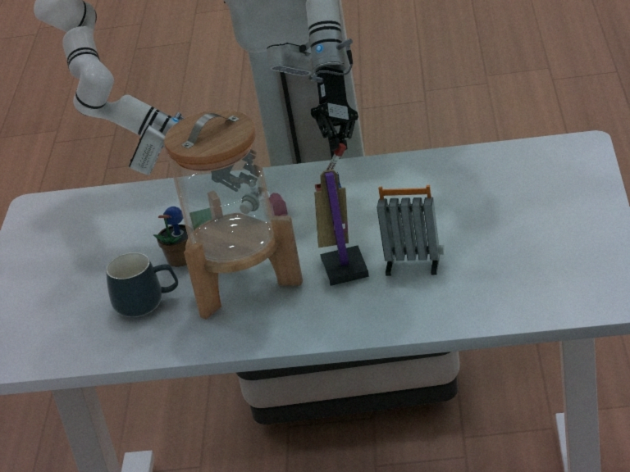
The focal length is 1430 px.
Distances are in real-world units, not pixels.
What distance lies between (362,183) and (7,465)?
1198 millimetres

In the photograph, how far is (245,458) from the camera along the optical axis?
3.249 meters

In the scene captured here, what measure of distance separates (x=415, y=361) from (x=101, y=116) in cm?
97.7

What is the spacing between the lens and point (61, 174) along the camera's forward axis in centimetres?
442.6

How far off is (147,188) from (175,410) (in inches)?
30.28

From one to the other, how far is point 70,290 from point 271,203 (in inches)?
15.97

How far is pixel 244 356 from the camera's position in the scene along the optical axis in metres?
2.366

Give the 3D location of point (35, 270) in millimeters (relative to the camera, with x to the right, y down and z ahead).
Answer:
(-523, 64, 2671)

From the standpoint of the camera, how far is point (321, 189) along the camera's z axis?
243.8cm

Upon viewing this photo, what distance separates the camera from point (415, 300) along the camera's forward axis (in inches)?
95.37

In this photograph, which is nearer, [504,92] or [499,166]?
[499,166]

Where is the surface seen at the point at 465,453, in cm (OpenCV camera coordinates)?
(33.3, 48.2, 315.7)

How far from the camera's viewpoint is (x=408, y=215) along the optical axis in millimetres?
2431

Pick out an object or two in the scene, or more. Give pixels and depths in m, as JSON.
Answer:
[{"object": "dark teal cup", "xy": [123, 275], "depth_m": 2.535}, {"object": "clear drink dispenser jar", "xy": [209, 192], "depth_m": 2.333}, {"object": "wooden lid", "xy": [206, 136], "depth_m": 2.342}, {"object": "radiator", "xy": [393, 228], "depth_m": 2.453}, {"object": "wooden dispenser stand", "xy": [285, 256], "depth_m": 2.472}]

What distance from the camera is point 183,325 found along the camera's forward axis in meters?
2.461

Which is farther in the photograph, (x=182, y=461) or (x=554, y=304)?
(x=182, y=461)

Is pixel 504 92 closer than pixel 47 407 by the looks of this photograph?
No

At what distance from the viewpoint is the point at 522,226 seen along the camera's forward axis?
2.552m
